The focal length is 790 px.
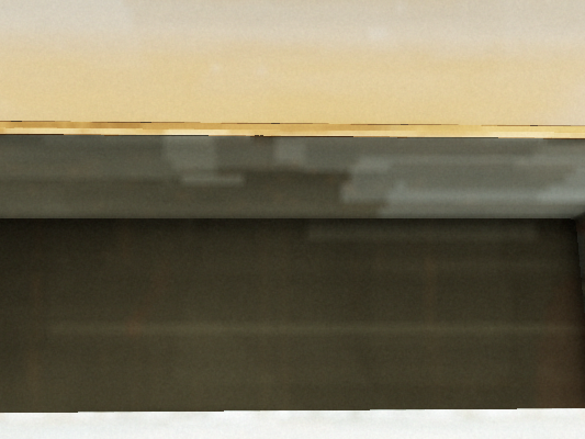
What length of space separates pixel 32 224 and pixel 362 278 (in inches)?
5.93

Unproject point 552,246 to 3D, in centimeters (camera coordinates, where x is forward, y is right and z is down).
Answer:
(36.7, 12.0, 1.2)

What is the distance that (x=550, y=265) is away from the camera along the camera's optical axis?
0.365 meters

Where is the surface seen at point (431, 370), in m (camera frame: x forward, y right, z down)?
(0.350, 0.062, 0.067)

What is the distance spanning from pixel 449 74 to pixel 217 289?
139 mm

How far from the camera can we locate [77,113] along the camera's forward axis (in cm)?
32.1

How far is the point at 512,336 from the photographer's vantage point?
1.169ft

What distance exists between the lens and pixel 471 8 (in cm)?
23.7

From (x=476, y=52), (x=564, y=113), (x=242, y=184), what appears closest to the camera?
(x=476, y=52)

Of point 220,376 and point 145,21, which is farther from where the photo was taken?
point 220,376

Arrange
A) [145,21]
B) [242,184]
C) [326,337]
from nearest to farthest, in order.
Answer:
[145,21] < [242,184] < [326,337]

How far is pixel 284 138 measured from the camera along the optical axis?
9.83 inches

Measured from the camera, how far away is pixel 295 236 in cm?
35.9

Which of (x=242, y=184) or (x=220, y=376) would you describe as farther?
(x=220, y=376)

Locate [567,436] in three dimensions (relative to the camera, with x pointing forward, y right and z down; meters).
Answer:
(0.064, 0.022, 0.018)

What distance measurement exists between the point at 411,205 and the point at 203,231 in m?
0.093

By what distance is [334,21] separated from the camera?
0.801 feet

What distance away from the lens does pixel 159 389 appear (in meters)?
0.340

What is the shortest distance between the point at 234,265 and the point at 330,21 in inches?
5.60

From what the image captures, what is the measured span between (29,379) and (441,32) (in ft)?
0.730

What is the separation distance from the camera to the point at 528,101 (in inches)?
12.37

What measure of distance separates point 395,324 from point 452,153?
4.37 inches

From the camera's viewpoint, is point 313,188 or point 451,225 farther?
point 451,225
